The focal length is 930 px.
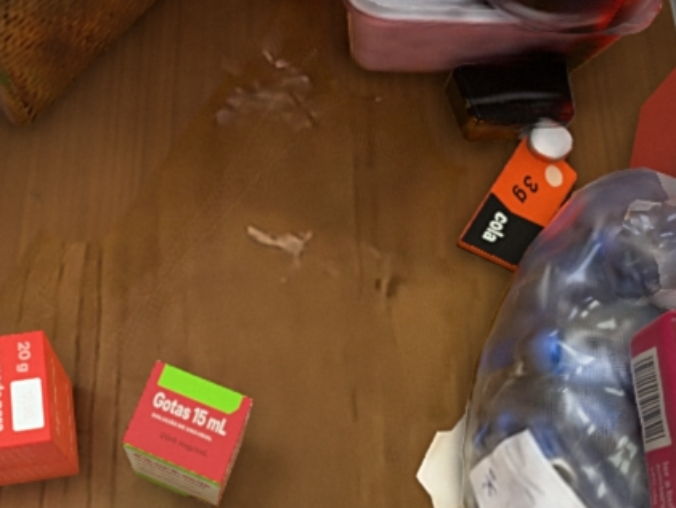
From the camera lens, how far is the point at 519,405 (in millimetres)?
402

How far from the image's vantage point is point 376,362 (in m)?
0.458

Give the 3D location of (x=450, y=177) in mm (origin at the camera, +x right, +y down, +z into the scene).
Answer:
(57, -40, 498)

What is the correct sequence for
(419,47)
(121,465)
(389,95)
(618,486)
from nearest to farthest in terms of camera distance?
(618,486), (121,465), (419,47), (389,95)

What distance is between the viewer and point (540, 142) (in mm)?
495

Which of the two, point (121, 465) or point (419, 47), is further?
point (419, 47)

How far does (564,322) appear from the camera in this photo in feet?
1.323

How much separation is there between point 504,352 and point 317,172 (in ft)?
0.441

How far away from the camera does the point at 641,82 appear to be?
1.754ft

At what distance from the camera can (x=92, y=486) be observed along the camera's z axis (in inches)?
16.47

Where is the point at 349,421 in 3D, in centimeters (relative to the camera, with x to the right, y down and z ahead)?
(0.3, 7.7, 44.6)

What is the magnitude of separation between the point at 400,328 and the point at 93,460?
158 millimetres

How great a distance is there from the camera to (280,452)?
1.431ft

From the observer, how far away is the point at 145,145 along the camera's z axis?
0.481m

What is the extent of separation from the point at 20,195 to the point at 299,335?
0.522 ft

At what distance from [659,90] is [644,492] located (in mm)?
214

